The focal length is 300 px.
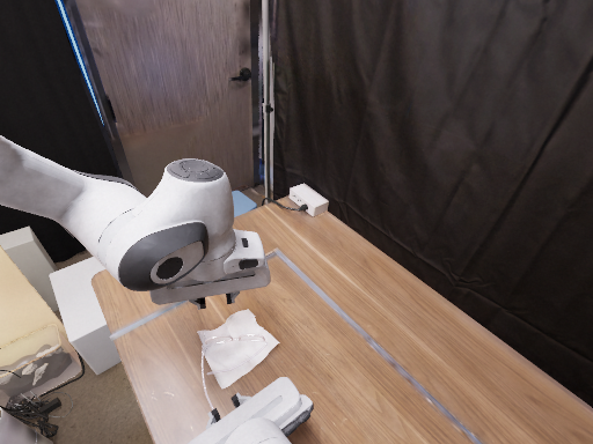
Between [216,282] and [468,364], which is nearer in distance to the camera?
[216,282]

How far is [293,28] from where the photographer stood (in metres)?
0.87

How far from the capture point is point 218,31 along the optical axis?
1809 millimetres

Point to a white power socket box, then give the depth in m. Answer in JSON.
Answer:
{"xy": [314, 200], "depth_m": 1.054}

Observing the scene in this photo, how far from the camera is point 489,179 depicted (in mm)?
644

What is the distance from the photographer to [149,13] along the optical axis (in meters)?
1.55

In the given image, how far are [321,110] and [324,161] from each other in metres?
0.16

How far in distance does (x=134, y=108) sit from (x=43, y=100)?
422 millimetres

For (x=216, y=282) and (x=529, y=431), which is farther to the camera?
(x=529, y=431)

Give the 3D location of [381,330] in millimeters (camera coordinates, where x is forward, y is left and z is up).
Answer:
(742, -211, -268)

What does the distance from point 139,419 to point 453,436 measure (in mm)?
1292

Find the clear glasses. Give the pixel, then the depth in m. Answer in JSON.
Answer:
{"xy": [226, 338], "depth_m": 0.671}

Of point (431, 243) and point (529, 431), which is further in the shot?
point (431, 243)

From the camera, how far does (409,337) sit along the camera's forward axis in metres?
0.73

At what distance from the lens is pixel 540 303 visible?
0.66 metres

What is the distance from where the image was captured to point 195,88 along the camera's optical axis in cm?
190.3

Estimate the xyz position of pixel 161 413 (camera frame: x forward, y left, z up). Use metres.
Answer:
(0.571, 0.257, -0.365)

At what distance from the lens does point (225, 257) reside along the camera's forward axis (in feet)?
1.46

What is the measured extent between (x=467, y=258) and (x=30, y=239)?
1759 mm
